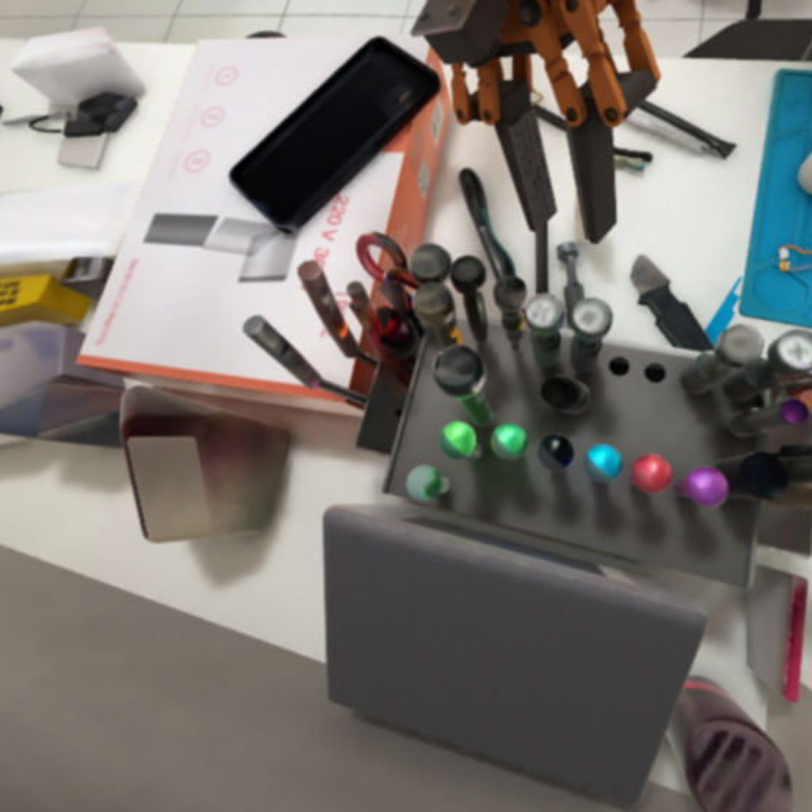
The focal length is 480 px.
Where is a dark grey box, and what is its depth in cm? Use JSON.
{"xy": [527, 659], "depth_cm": 20.8}
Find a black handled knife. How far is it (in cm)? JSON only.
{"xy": [685, 330], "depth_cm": 35.0}
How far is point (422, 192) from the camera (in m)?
0.40
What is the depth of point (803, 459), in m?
0.21
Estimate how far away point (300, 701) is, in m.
0.28
